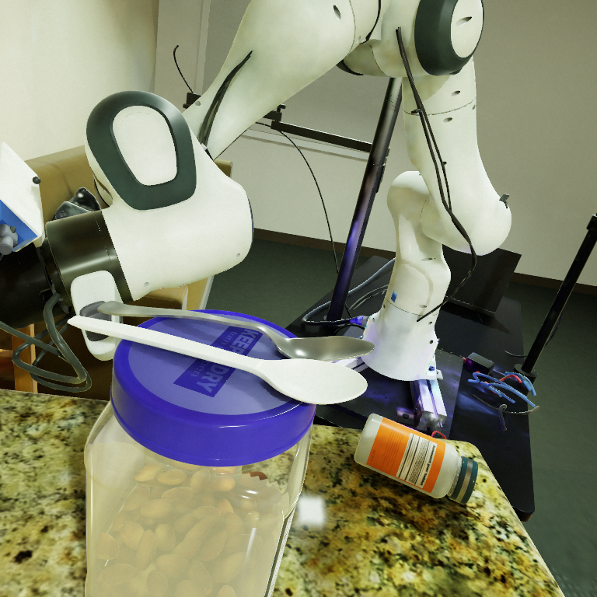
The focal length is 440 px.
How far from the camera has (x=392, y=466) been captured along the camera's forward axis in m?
0.399

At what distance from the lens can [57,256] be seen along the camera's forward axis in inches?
13.89

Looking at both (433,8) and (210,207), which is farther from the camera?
(433,8)

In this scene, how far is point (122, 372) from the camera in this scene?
214 mm

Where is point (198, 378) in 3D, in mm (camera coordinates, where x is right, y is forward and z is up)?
(-50, 222, -40)

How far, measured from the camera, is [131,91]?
0.389 metres

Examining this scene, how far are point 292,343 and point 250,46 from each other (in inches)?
14.30

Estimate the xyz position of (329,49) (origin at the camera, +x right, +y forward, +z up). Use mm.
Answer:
(32, 464, 262)

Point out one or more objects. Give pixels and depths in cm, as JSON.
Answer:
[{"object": "white spoon", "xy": [316, 378], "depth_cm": 23.3}, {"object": "metal spoon", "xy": [307, 346], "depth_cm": 26.5}, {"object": "power brick", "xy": [480, 364], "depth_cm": 110.3}]

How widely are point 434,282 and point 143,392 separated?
0.694m

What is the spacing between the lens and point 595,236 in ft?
3.297

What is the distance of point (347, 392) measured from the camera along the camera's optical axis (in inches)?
8.62

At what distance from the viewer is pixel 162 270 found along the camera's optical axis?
39.2 cm

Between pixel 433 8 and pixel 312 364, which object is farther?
pixel 433 8

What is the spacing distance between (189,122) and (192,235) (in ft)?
0.641

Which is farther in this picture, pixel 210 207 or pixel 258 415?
pixel 210 207

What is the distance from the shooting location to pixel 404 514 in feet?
1.270

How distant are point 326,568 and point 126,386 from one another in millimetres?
225
